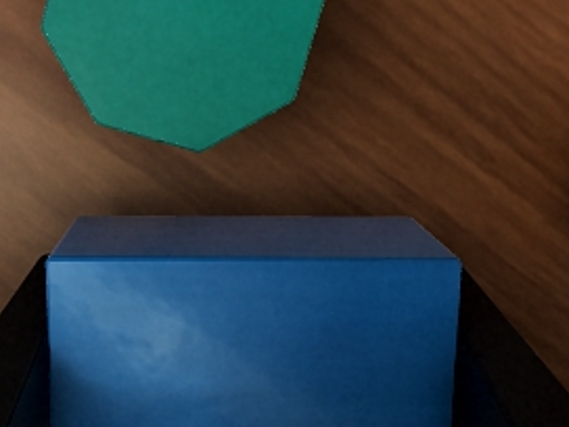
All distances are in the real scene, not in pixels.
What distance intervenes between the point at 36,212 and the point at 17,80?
0.025 m

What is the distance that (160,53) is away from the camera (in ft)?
0.343

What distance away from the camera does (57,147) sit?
0.482 feet

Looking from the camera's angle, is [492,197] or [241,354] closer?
[241,354]

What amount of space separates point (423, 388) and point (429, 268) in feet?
0.059

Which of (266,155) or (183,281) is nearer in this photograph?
(183,281)

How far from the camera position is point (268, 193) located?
15.2 centimetres

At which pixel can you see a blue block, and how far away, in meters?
[323,296], 0.117 meters

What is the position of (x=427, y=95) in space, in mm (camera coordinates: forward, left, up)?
(151, -26, 22)

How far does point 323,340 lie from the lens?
11.9 centimetres

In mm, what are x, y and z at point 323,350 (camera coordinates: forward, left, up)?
(119, -5, -20)

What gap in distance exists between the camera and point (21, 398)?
0.353ft

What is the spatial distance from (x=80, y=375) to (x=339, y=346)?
0.038m

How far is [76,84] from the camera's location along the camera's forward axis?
10.5 cm

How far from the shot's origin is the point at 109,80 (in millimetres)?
105

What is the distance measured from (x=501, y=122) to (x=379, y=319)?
0.054 meters

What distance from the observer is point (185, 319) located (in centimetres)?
11.6
